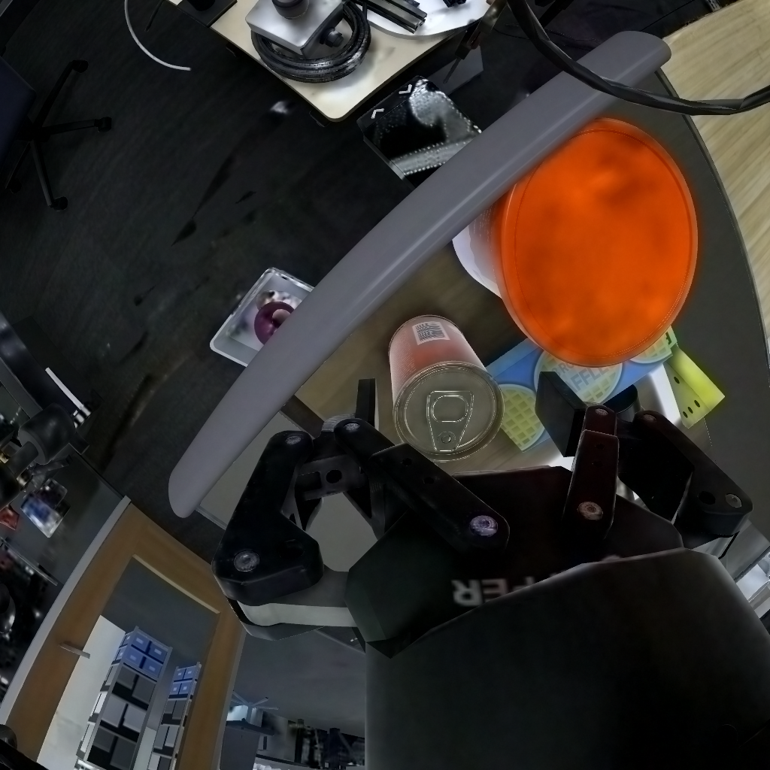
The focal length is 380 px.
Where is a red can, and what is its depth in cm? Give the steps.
Pixel: (449, 410)
Edge pixels: (392, 391), (498, 384)
Span in pixels = √((498 - 392)² + (391 - 384)²) = 106 px
Real span ≈ 5.0 cm
Distance = focal length × real span / span in pixels = 380 × 5.0 / 106 = 17.9 cm
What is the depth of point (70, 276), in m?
1.159
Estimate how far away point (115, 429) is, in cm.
147.4
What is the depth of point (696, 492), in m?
0.074
